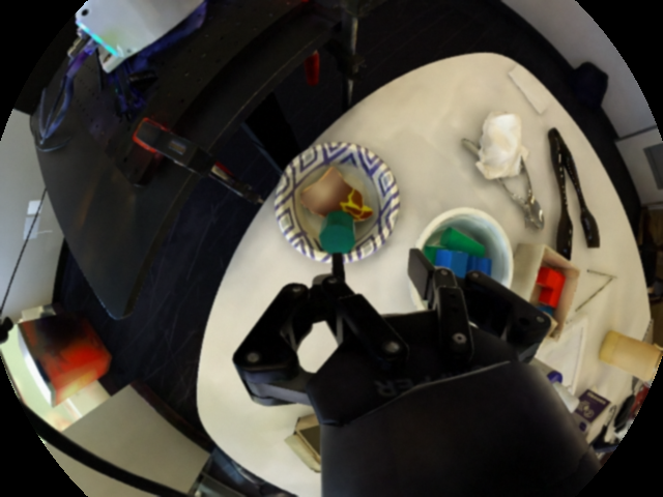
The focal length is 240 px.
Which is nearer to us in this shot, the toy steak at pixel (328, 184) or the surface at (178, 225)?

The toy steak at pixel (328, 184)

I'd like the distance from the camera to the surface at (295, 357).

78 millimeters

How far from the camera would you say the silver spoon at pixel (536, 215) is?

306 millimeters

From where this photo was taken, how far away is the napkin at pixel (508, 132)?

267 millimeters

Determine whether the green block at pixel (329, 237) is positioned at a distance of less than 500 millimeters from the camera. Answer yes or no.

Yes

Who's closer to the camera, the surface at (214, 284) or the surface at (99, 223)?

The surface at (99, 223)

